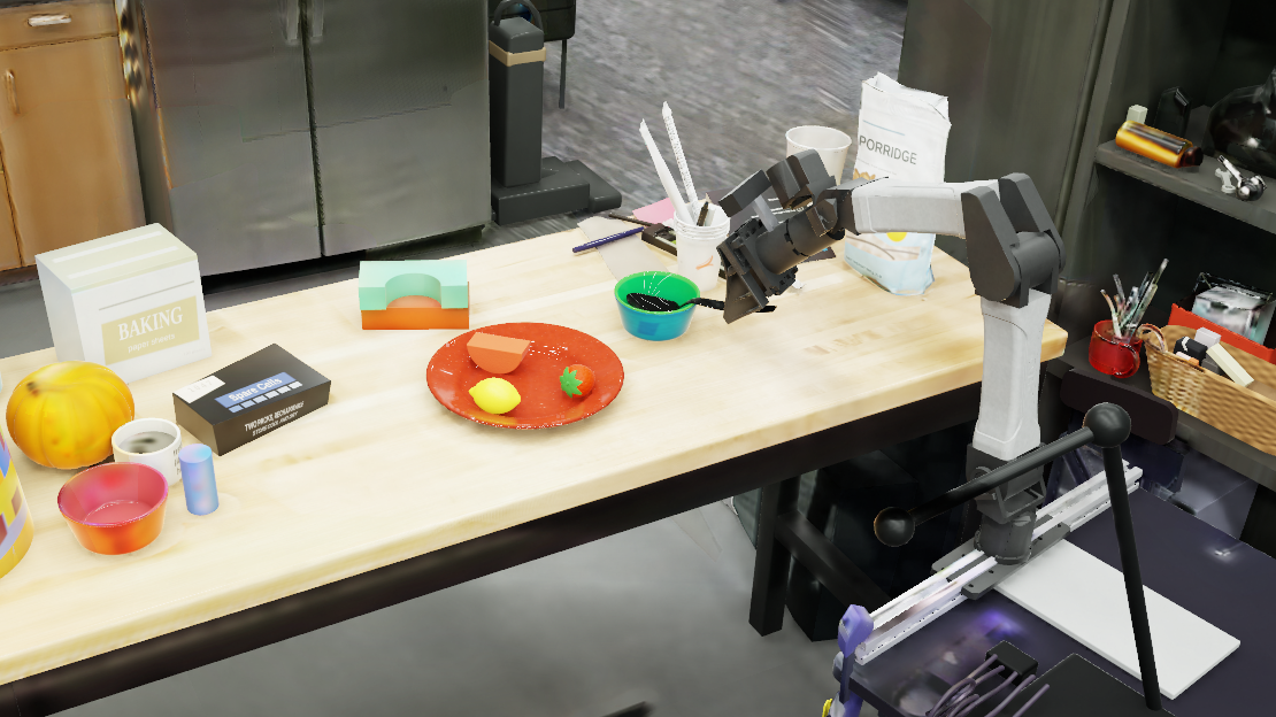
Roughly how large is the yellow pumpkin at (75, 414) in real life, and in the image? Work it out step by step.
Physical size ≈ 14.5 cm
Endpoints: (6, 414), (134, 414)
Size in pixels = 134 − 6 = 128 px
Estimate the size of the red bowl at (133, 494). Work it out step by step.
Physical size ≈ 11.4 cm
Endpoints: (58, 508), (165, 508)
Size in pixels = 165 − 58 = 107 px
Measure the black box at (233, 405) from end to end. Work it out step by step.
Physical size ≈ 17.8 cm
Endpoints: (186, 429), (312, 368)
Size in pixels = √((312 − 186)² + (429 − 368)²) = 140 px
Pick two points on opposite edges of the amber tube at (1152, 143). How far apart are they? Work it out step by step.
Physical size ≈ 13.3 cm
Endpoints: (1117, 131), (1202, 161)
Size in pixels = √((1202 − 1117)² + (161 − 131)²) = 90 px
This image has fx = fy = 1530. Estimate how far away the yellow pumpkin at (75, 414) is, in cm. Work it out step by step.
Depth = focal length × physical size / size in pixels = 1530 × 14.5 / 128 = 173.3 cm
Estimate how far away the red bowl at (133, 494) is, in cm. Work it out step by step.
Depth = focal length × physical size / size in pixels = 1530 × 11.4 / 107 = 163.0 cm
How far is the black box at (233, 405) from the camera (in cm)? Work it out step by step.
Depth = focal length × physical size / size in pixels = 1530 × 17.8 / 140 = 194.5 cm
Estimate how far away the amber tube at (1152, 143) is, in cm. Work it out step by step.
Depth = focal length × physical size / size in pixels = 1530 × 13.3 / 90 = 226.1 cm
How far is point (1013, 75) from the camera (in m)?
2.46
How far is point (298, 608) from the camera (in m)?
1.76
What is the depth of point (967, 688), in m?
1.67
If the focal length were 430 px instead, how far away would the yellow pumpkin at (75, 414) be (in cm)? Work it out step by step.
Depth = focal length × physical size / size in pixels = 430 × 14.5 / 128 = 48.7 cm
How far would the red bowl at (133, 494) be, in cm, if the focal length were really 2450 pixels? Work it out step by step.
Depth = focal length × physical size / size in pixels = 2450 × 11.4 / 107 = 261.0 cm
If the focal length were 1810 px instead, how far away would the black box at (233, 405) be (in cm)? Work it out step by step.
Depth = focal length × physical size / size in pixels = 1810 × 17.8 / 140 = 230.1 cm
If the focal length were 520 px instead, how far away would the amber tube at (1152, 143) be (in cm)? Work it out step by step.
Depth = focal length × physical size / size in pixels = 520 × 13.3 / 90 = 76.8 cm
